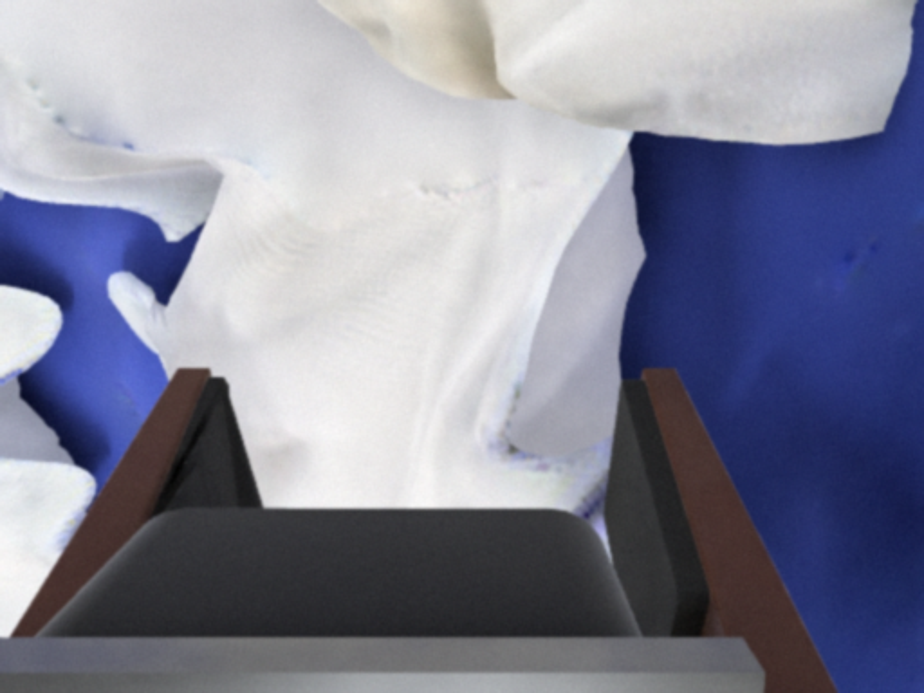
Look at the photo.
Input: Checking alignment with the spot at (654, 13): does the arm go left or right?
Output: right
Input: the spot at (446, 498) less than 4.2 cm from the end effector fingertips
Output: yes
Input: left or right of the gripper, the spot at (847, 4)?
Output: right
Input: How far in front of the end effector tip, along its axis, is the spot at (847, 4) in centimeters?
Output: 2.6
